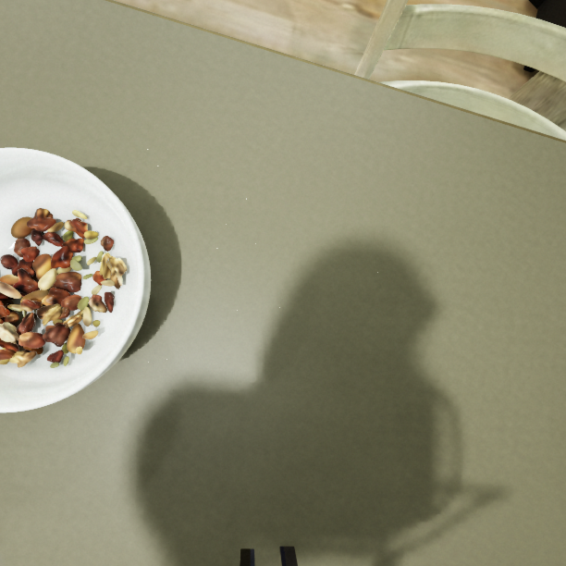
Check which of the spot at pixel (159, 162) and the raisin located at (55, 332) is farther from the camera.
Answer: the spot at pixel (159, 162)
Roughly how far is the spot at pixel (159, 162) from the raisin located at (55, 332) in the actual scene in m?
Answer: around 0.161 meters
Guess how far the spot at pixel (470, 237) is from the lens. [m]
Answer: around 0.298 meters
